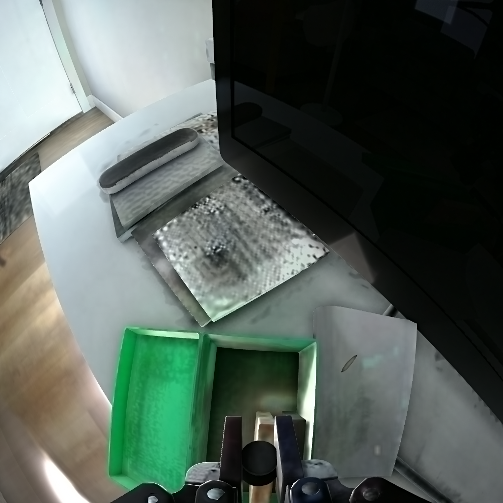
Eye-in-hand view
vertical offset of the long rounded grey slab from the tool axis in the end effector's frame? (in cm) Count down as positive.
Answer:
-18
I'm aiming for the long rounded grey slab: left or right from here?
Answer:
left
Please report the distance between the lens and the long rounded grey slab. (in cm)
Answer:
28
